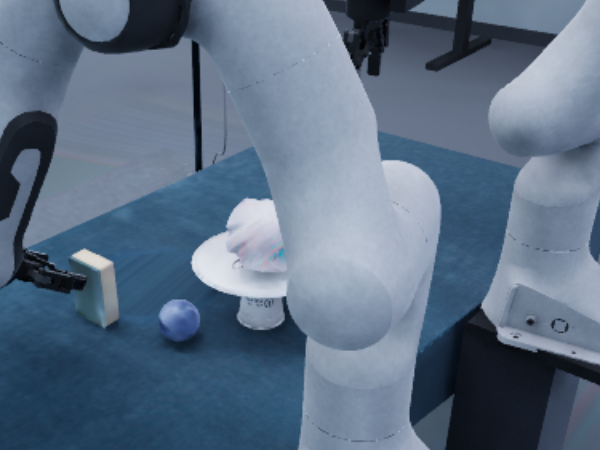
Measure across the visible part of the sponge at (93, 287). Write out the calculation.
True size ≈ 11.5 cm
Endpoints: (89, 251), (99, 324)
Size in pixels = √((99 - 89)² + (324 - 251)²) = 74 px
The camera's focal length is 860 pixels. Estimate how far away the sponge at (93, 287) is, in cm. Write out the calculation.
Depth = focal length × true size / size in pixels = 860 × 11.5 / 74 = 133.6 cm
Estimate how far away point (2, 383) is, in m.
1.213
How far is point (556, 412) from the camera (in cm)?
131.0
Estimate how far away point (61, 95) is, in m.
0.882
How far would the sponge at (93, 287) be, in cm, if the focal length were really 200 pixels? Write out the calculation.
Depth = focal length × true size / size in pixels = 200 × 11.5 / 74 = 31.1 cm
